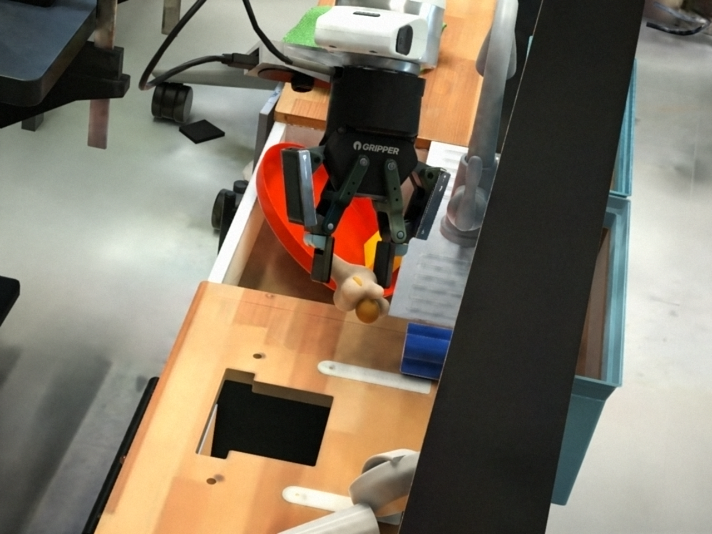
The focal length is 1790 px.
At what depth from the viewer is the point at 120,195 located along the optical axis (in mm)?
2738

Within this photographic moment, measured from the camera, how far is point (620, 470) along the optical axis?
2.327 metres

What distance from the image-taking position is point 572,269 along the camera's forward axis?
105.5 cm

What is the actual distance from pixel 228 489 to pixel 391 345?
0.784 feet

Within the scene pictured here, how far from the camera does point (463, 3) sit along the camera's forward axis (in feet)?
6.844

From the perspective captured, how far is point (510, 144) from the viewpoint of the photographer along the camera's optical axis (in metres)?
1.019

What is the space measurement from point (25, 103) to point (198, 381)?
0.294 metres

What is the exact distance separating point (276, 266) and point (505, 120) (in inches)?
10.71

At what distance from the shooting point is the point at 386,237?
56.55 inches

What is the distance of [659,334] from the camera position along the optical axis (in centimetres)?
261.3

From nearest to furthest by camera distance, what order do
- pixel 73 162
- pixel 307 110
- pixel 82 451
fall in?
pixel 307 110
pixel 82 451
pixel 73 162

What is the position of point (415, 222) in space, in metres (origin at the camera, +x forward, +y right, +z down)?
(1.436, 0.048, -0.036)

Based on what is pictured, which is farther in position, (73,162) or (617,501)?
(73,162)

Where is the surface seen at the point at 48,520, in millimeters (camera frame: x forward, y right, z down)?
(2100, -362, 298)

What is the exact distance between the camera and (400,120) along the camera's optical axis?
1388 millimetres

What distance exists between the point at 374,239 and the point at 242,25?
1.624m

